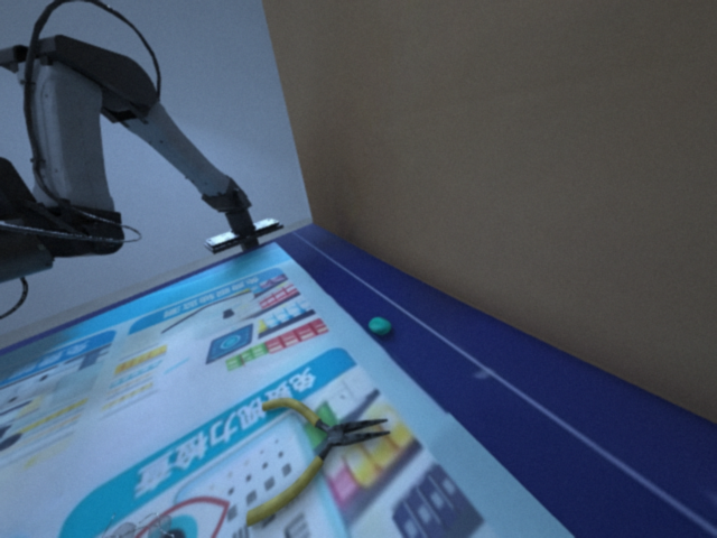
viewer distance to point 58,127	28.7 centimeters
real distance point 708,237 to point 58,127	64.2 centimeters
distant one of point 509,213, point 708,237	point 509,213
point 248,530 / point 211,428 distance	9.4 centimeters
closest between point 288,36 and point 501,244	point 501,244
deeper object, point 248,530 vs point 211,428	point 211,428
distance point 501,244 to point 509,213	3.6 centimeters
